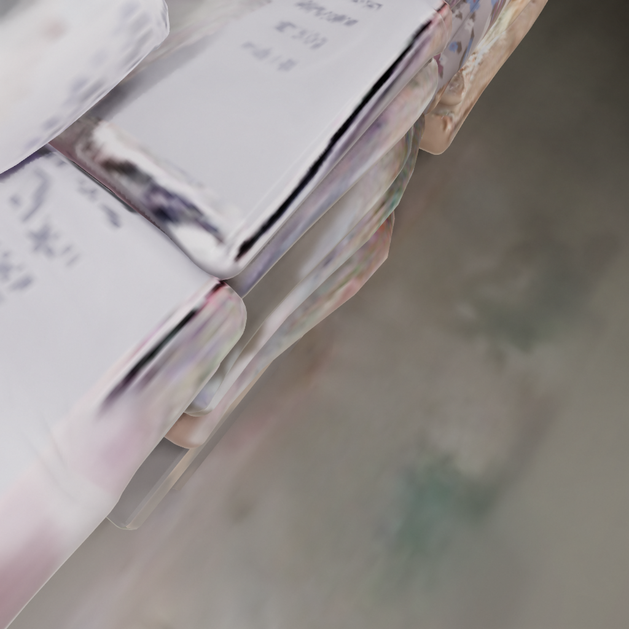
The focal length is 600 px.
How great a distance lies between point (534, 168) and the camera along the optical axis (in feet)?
2.32

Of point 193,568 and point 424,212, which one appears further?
point 424,212

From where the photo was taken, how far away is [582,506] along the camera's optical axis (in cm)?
56.9

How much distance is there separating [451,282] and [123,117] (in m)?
0.46

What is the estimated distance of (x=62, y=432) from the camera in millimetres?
206

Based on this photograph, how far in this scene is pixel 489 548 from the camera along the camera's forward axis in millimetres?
557

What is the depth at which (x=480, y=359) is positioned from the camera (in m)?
0.62

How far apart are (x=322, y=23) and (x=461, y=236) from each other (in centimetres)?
42.3

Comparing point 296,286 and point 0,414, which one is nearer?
point 0,414

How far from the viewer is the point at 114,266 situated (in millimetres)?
239

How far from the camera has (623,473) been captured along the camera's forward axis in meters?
0.58

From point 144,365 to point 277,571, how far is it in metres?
0.40

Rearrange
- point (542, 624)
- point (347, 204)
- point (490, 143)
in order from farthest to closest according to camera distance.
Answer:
point (490, 143), point (542, 624), point (347, 204)

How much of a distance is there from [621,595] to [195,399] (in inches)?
17.51

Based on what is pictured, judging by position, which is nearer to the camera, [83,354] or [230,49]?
[83,354]

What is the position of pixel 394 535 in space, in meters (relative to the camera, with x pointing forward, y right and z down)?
(0.562, 0.075, 0.206)

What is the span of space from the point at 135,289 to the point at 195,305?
24mm

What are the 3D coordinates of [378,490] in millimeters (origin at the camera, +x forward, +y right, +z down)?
(576, 61, 168)

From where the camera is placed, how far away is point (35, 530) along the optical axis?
0.676 ft

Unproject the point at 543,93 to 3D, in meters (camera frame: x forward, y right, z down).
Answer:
(0.747, 0.285, -0.274)

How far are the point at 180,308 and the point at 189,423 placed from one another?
0.21m

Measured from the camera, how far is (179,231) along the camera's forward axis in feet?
0.81

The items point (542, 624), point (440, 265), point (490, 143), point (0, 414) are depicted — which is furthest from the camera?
point (490, 143)
